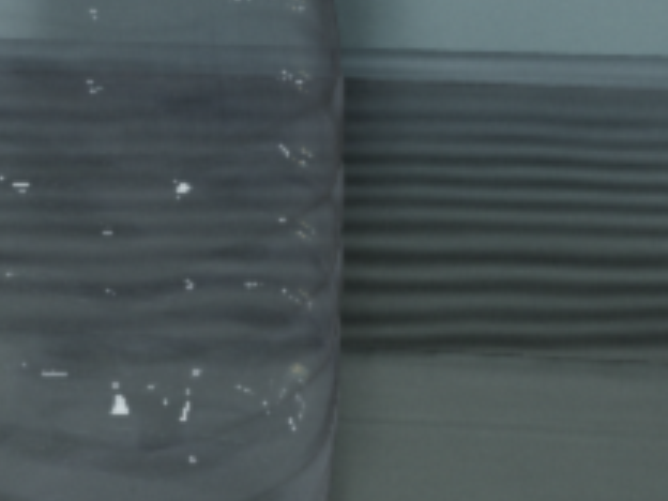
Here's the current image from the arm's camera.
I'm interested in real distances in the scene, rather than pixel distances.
**Estimate the distance that separates point (631, 483) and point (377, 171). Reply in plain English.**
The straight-line distance between point (631, 483) and point (377, 171) is 2.5 in.

**At what distance from the camera does point (640, 467) appear? Reply in plain English.**
Relative to the camera, point (640, 467) sits at a depth of 9.1 in.

**Quick check: how far is point (573, 69) from point (409, 59)? Reply in plain English.**
The actual distance between point (573, 69) and point (409, 59) is close to 1.1 in.

**From the camera's point of view, is point (627, 91) more than 7.3 in away? Return a boolean.**
True

